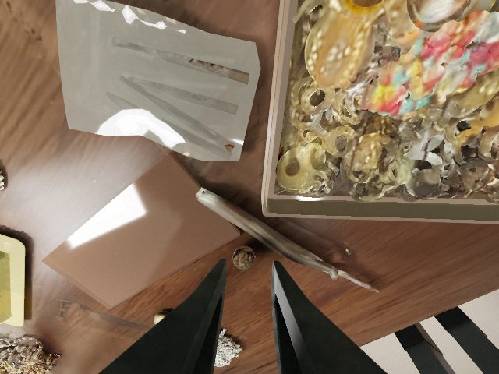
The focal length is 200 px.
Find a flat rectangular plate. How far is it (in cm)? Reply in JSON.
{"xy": [136, 252], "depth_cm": 11.4}
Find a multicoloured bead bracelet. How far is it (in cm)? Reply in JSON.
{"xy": [432, 71], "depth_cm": 5.0}
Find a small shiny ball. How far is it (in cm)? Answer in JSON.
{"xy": [247, 260], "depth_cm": 10.3}
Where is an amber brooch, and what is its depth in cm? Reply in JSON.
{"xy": [344, 34], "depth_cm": 5.8}
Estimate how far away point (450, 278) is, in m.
0.121
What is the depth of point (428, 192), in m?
0.078
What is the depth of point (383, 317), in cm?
13.7
